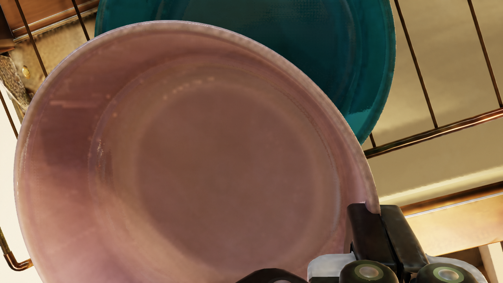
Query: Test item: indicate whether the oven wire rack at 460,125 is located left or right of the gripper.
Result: right
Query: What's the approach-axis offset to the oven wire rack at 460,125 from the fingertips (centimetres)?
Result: 8.7
